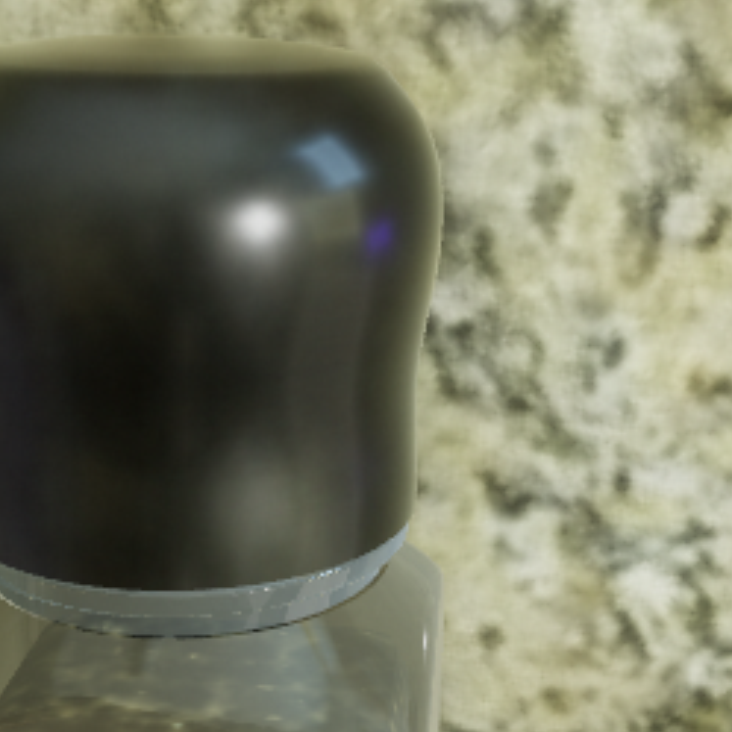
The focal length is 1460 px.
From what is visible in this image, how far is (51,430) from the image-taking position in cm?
12.3

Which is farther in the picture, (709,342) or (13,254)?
(709,342)

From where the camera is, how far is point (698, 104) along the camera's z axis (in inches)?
6.23

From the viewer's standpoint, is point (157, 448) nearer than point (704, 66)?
Yes

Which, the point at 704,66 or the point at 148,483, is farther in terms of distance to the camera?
the point at 704,66

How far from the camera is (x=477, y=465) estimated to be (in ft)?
0.563

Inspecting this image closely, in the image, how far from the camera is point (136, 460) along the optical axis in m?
0.122

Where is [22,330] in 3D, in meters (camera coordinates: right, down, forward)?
(-0.028, -0.003, 0.120)

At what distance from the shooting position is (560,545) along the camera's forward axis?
0.173m

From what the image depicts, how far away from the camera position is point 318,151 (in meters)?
0.119

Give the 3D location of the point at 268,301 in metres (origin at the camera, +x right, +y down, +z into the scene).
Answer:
(-0.008, -0.005, 0.118)

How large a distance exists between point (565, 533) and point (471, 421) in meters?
0.018

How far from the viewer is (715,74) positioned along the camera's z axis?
6.19 inches

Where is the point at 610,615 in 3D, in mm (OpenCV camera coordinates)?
(30, 30, 175)

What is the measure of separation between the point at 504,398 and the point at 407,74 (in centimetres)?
3.8

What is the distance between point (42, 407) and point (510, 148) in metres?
0.064

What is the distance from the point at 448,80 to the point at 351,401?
0.047 metres

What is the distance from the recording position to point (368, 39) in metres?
0.159

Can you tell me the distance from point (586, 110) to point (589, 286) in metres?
0.019

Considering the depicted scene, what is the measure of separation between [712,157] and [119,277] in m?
0.073

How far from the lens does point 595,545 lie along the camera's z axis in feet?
0.568
